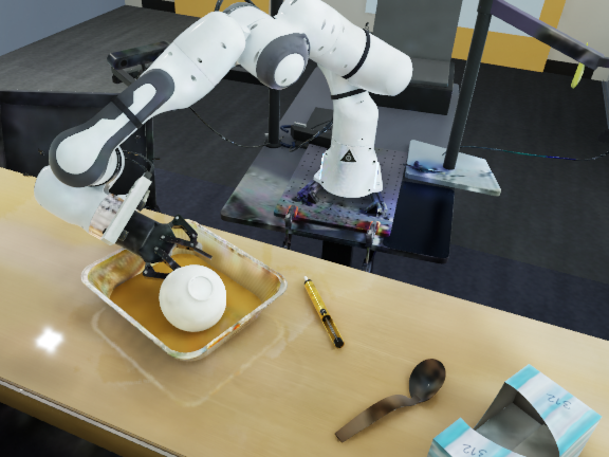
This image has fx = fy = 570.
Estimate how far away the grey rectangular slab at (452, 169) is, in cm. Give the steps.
Physical size ~ 26.2 cm
Edge pixels: (407, 157), (496, 182)
Size in the image = sqrt((496 - 407)**2 + (182 - 157)**2) = 92 px
Distance from the camera = focal length * physical size / size in the image = 570 * 26.2 / 92 = 162.3 cm
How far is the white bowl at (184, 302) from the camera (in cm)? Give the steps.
Physical size ~ 12.2 cm
Edge pixels: (192, 264), (192, 331)
Size in the image = 331 - 264 = 67 px
Distance from the camera = focal length * physical size / size in the image = 570 * 12.2 / 67 = 103.8 cm
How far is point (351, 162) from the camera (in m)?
1.437
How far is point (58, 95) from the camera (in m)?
1.548
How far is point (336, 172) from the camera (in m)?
1.468
